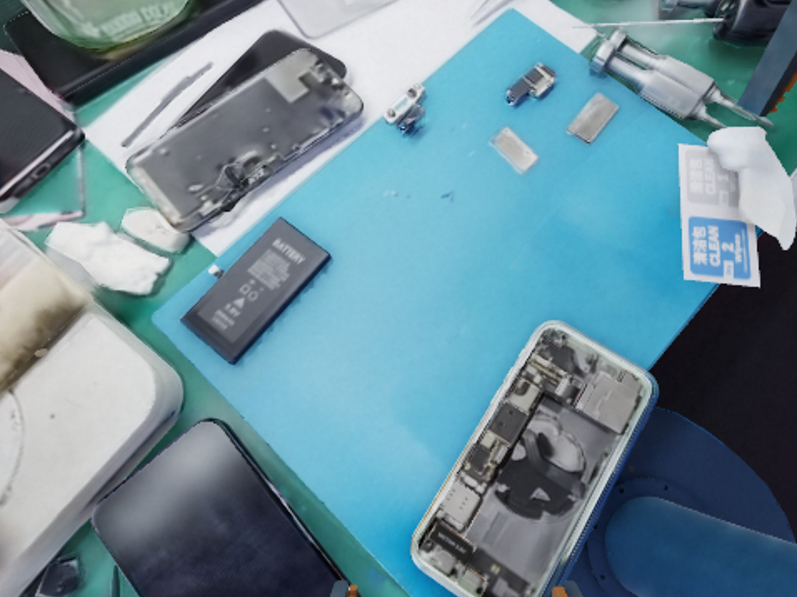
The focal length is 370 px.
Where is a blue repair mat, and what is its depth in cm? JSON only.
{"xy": [427, 297], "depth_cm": 22.0}
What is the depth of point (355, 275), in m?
0.223
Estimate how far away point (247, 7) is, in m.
0.270
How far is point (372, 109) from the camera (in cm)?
25.2
